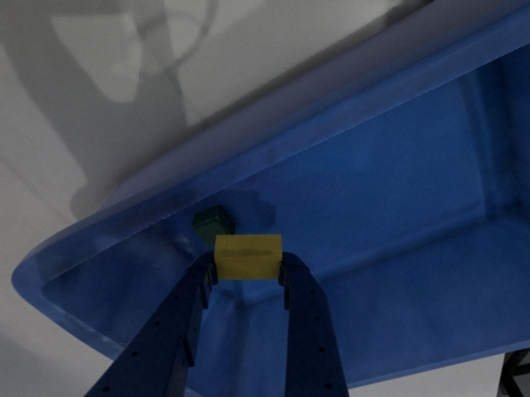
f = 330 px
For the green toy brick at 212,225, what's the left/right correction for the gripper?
Left by 22 millimeters
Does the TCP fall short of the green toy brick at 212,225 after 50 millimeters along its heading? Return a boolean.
False
